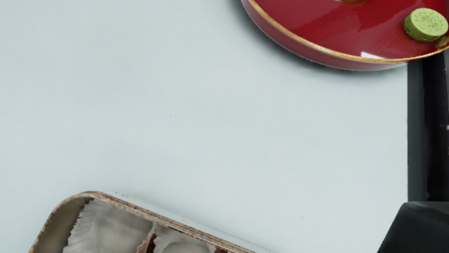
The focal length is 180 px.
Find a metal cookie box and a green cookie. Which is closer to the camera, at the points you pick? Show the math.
Metal cookie box: pixel (56, 230), depth ≈ 12.2 cm
Green cookie: pixel (432, 23), depth ≈ 21.7 cm
Depths: 12.2 < 21.7
Closer to the camera: metal cookie box
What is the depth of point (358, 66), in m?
0.199
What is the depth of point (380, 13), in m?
0.232
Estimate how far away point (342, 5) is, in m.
0.235
